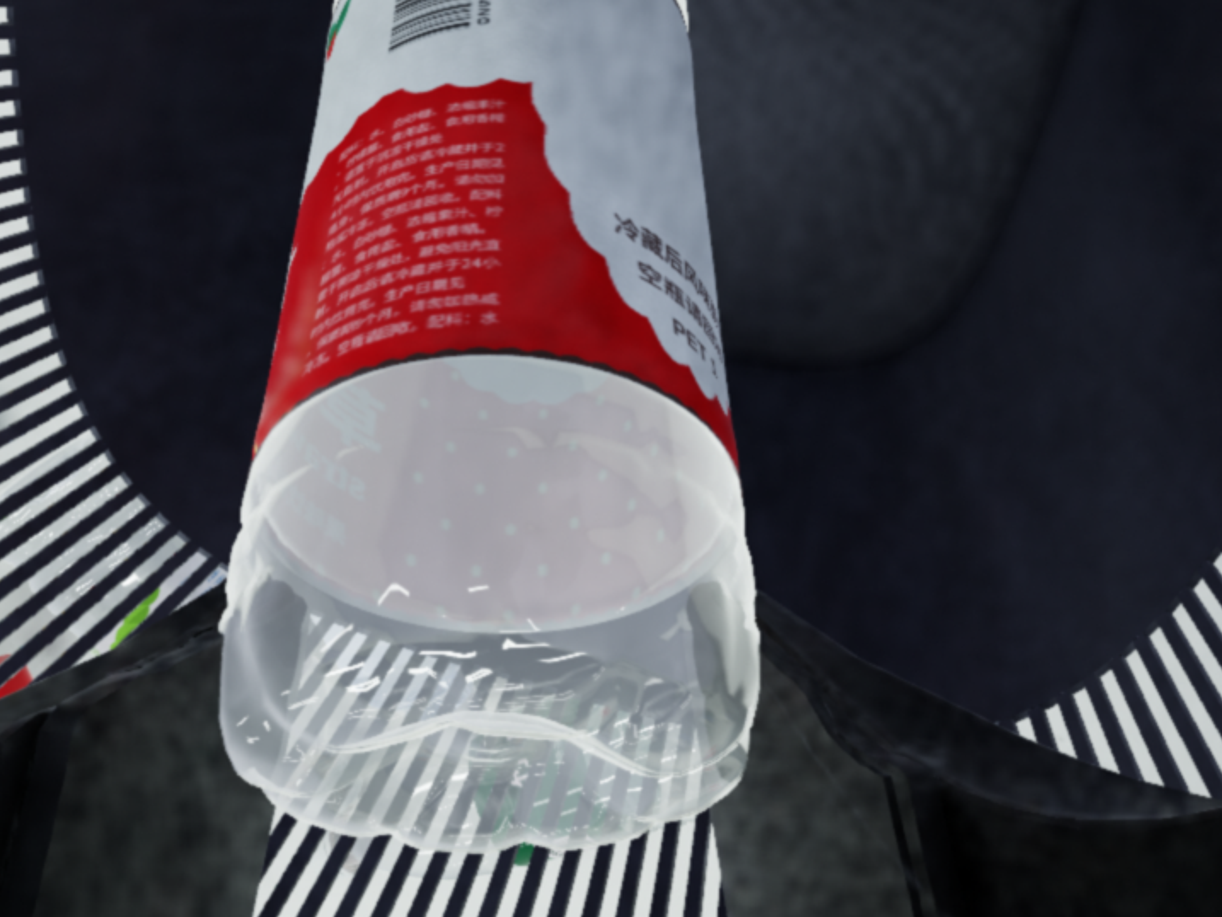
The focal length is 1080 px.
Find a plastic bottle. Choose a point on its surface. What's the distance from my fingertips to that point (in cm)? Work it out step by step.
Where the fingertips would meet: pixel (495, 566), depth ≈ 14.5 cm
Plastic bottle: pixel (515, 294), depth ≈ 11.8 cm
Ahead = object depth - fingertip depth = 11.8 - 14.5 = -2.7 cm
Right of the fingertips ≈ 0.3 cm
Down from the fingertips ≈ -3.2 cm
Straight-line distance = sqrt(ahead^2 + right^2 + down^2) = sqrt((-2.7)^2 + 0.3^2 + (-3.2)^2) = 4.2 cm
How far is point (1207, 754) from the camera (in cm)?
16.5
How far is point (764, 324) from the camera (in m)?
0.385
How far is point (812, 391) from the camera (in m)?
0.368
